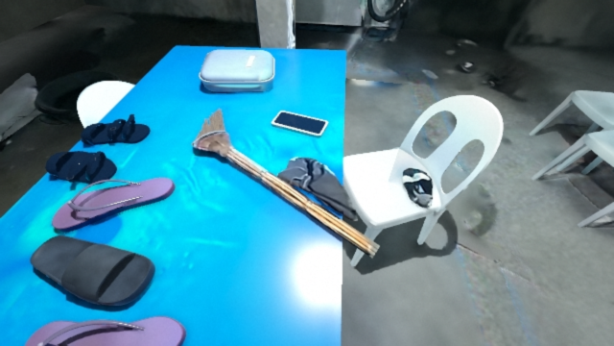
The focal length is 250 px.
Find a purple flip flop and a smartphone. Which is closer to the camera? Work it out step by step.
Purple flip flop: at (81, 217), depth ~ 56.5 cm
Smartphone: at (296, 121), depth ~ 82.2 cm
Depths: 56.5 < 82.2
Closer: purple flip flop
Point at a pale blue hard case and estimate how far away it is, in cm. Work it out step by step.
Position in the image: (255, 73)
Opposite edges: (200, 71), (274, 71)
Size in pixels = 274 - 200 = 74 px
Real size ~ 26.5 cm
Depth = focal length * real size / size in pixels = 250 * 26.5 / 74 = 89.5 cm
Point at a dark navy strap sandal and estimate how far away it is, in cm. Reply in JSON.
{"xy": [61, 167], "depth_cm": 66.9}
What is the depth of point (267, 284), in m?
0.501
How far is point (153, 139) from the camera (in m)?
0.763
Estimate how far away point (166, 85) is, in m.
0.962
